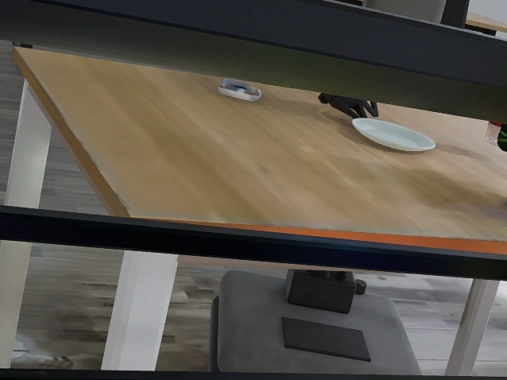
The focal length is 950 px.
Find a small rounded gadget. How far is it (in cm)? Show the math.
Location: (246, 90)
Endpoints: (219, 85), (261, 95)
Size in the image = √((261 - 219)² + (95 - 85)²) = 43 px
True size ≈ 7.7 cm
Distance = focal length · true size / size in the image = 950 · 7.7 / 43 = 170.1 cm
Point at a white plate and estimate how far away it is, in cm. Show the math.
Location: (423, 142)
Endpoints: (352, 123), (433, 147)
Size in the image = √((433 - 352)² + (147 - 123)²) = 84 px
True size ≈ 14.7 cm
Distance = focal length · true size / size in the image = 950 · 14.7 / 84 = 166.2 cm
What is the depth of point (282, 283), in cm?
244.2
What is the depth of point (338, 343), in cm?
216.4
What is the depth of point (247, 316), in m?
2.199
